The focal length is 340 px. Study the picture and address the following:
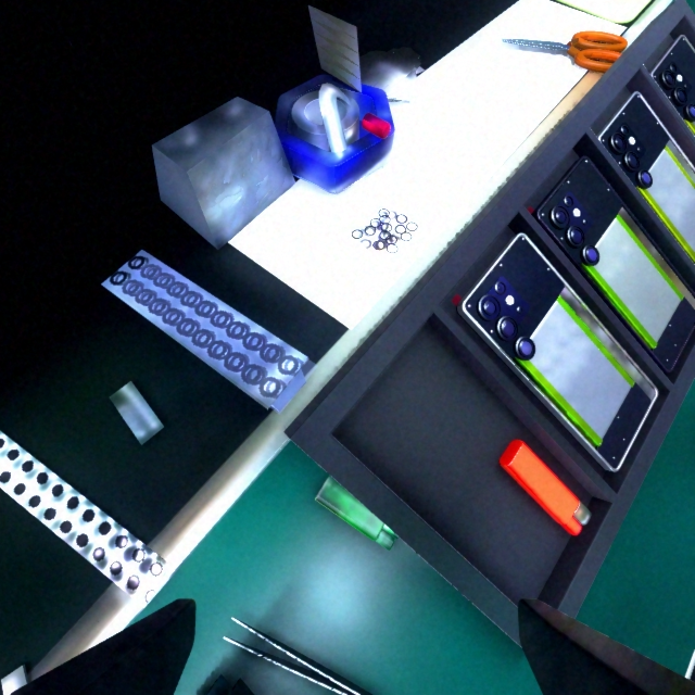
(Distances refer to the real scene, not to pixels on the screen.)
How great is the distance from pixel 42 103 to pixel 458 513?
54.8 centimetres

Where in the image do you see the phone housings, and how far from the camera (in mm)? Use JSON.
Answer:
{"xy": [553, 316], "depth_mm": 232}

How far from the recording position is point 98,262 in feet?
1.063

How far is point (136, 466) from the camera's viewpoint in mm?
256

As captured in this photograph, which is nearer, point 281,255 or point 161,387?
point 161,387

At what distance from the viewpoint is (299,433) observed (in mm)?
168

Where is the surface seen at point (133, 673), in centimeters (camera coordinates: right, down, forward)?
(-3.7, 5.6, 5.8)

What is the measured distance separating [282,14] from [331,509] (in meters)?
0.646

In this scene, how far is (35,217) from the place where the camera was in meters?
0.343

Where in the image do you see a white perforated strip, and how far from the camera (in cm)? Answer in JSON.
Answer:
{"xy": [93, 539], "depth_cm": 23.5}

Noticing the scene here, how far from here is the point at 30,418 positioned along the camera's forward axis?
10.57 inches

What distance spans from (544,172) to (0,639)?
1.558ft

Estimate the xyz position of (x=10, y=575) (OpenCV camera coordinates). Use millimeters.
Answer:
(-229, 155, 229)

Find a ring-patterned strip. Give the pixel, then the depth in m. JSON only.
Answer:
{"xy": [247, 349], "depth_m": 0.229}

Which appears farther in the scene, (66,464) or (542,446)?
(66,464)

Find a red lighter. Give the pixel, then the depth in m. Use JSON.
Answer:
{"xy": [547, 495], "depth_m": 0.212}

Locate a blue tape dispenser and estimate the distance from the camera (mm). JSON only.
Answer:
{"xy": [348, 137], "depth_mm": 353}

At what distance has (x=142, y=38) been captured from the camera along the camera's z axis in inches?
15.21

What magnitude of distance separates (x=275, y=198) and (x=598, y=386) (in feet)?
1.081

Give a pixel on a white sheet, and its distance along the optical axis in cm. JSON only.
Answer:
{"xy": [300, 228], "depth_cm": 33.9}

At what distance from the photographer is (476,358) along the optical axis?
20.4 cm

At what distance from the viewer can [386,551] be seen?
0.242 m

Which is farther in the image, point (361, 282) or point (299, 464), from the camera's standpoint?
point (361, 282)
